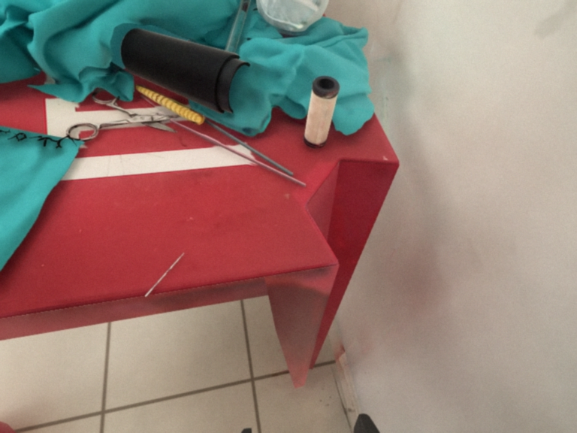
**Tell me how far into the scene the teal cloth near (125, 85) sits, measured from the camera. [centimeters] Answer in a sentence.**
The camera's distance to the teal cloth near (125, 85) comes out to 29.0 cm.

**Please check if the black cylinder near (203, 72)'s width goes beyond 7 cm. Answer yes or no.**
No.

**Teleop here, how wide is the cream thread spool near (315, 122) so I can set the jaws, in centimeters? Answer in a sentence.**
To fit around the cream thread spool near (315, 122), the fingers should spread 1.9 cm.

